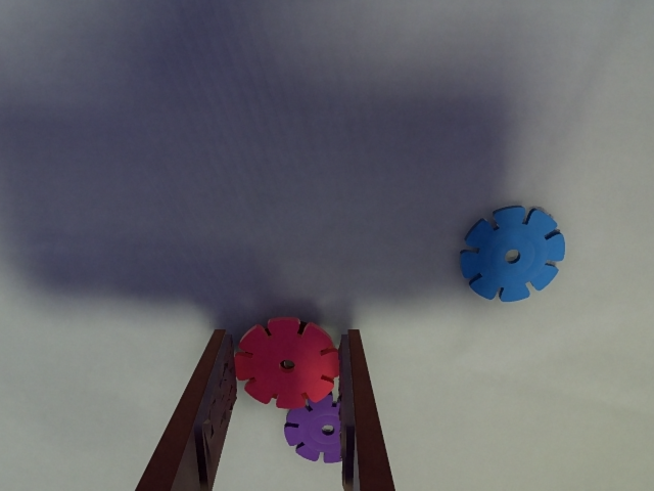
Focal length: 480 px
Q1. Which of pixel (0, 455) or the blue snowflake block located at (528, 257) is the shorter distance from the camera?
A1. the blue snowflake block located at (528, 257)

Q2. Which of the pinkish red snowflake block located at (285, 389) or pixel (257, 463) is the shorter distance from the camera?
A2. the pinkish red snowflake block located at (285, 389)

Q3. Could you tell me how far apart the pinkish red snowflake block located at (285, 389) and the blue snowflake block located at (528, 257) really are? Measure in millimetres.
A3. 88 millimetres

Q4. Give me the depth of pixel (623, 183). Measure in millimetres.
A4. 147 millimetres

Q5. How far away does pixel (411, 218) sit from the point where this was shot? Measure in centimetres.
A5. 15.1 centimetres

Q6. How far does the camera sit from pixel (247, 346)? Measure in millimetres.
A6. 146 millimetres

